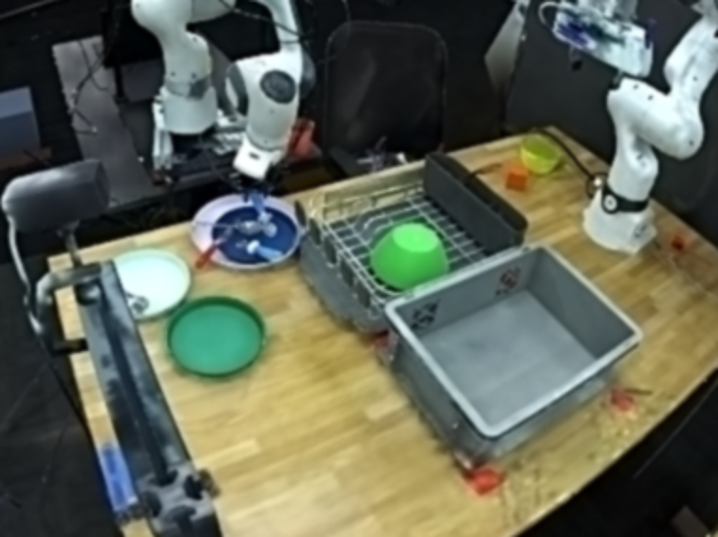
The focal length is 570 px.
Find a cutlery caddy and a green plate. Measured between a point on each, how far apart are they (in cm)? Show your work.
Cutlery caddy: pixel (482, 207), depth ~ 110.1 cm
Green plate: pixel (224, 348), depth ~ 97.5 cm
Difference in the image plane ~ 55.9 cm
Depth difference = 110.1 - 97.5 = 12.6 cm
Total distance = sqrt(difference in the image plane**2 + depth difference**2) = sqrt(55.9**2 + 12.6**2) = 57.3 cm
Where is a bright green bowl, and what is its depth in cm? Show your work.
Pixel: (420, 263)
Edge pixels: (372, 270), (441, 242)
Size in pixels = sqrt((441 - 372)**2 + (270 - 242)**2) = 74 px
True size ~ 14.2 cm
Depth = focal length * true size / size in pixels = 570 * 14.2 / 74 = 109.4 cm
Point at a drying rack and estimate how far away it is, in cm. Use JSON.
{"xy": [365, 293], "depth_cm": 92.8}
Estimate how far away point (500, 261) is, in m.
1.011
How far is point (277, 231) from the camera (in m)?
1.240
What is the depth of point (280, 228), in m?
1.251
